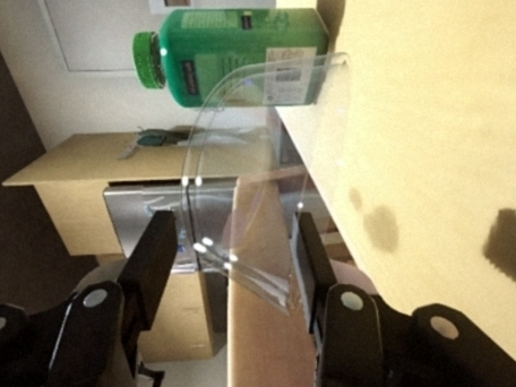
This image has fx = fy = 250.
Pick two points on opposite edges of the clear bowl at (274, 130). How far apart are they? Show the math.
Real size ≈ 10.8 cm
Edges: (237, 283), (282, 61)
Apparent size = √((282 - 237)² + (283 - 61)²) = 227 px
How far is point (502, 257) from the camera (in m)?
0.09
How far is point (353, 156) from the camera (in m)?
0.20
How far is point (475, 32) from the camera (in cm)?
9.5
